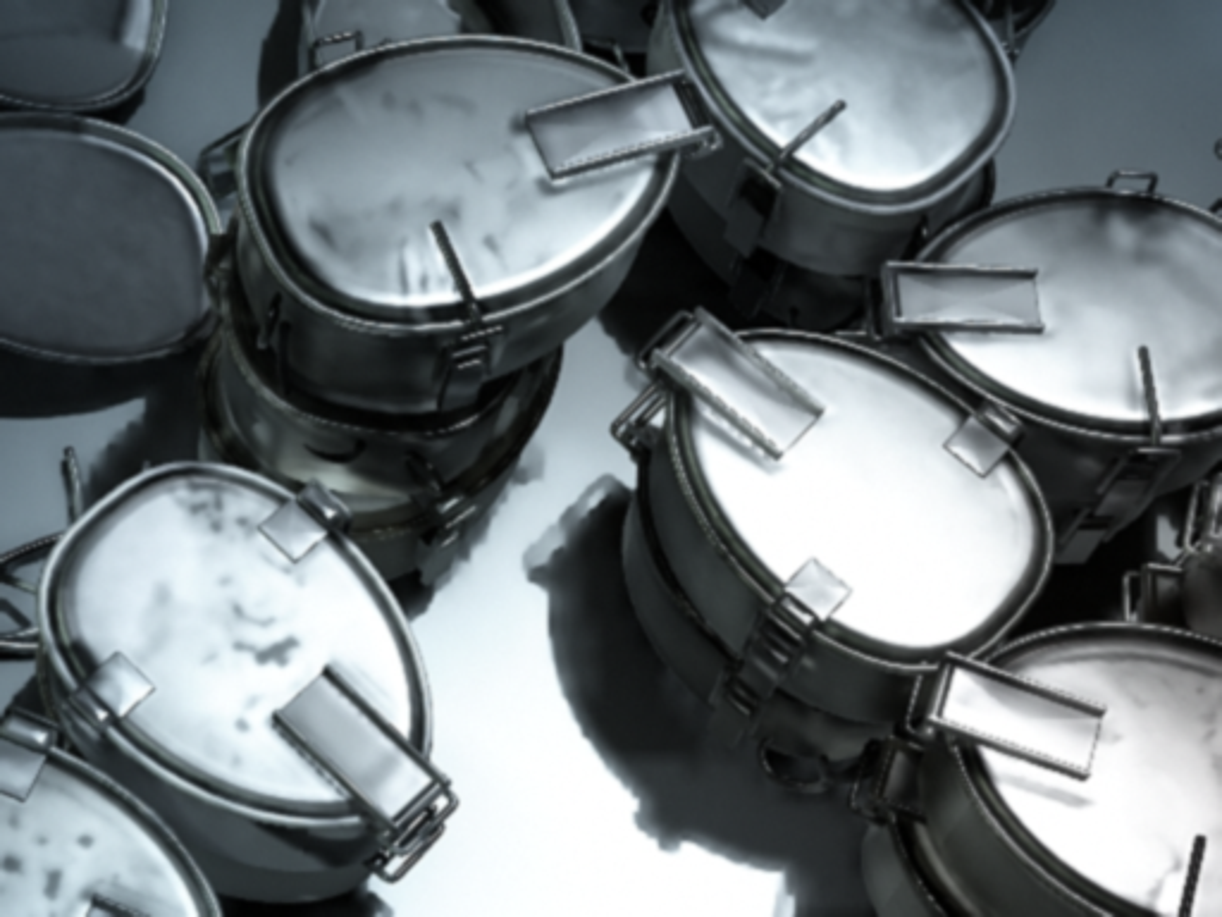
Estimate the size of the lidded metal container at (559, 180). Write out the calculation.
Physical size ≈ 14.9 cm
Edge pixels: (238, 198), (641, 242)
Apparent size = √((641 − 238)² + (242 − 198)²) = 405 px
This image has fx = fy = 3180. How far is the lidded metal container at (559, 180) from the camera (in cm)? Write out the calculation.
Depth = focal length × physical size / apparent size = 3180 × 14.9 / 405 = 117.0 cm
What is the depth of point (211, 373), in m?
1.283
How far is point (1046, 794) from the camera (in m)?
1.180
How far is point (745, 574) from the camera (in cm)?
120.5
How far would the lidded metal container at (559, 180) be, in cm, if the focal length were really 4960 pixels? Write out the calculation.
Depth = focal length × physical size / apparent size = 4960 × 14.9 / 405 = 182.5 cm
